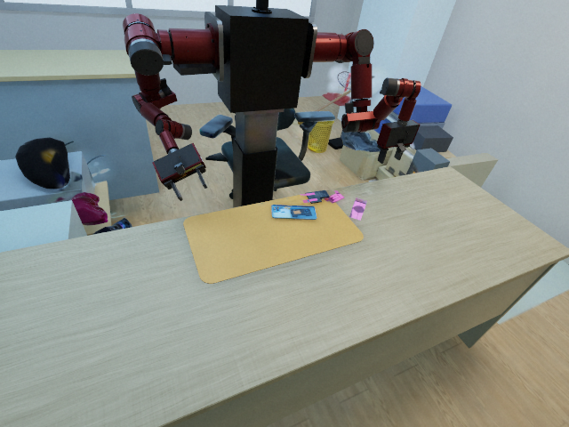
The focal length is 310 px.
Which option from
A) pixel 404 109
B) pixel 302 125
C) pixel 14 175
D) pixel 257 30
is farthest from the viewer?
pixel 302 125

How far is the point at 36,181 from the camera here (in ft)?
4.509

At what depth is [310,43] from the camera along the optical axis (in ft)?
3.782

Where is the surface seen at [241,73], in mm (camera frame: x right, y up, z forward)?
(-152, 495, 1112)

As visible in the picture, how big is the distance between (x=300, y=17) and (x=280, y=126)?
103.5 centimetres

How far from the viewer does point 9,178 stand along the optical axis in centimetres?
143.3

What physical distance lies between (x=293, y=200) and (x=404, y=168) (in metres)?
1.605

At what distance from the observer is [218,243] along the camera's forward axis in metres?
1.008

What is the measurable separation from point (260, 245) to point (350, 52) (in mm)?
863

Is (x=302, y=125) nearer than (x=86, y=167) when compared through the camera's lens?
No

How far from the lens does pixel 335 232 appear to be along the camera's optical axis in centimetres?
110.5

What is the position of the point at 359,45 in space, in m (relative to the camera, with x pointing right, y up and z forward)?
(0.295, 0.657, 1.234)

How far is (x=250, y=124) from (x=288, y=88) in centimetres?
20.6

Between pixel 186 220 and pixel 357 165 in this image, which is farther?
pixel 357 165

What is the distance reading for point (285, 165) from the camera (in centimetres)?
195.1

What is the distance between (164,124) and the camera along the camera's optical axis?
3.573 ft

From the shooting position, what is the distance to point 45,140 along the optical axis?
1.487m
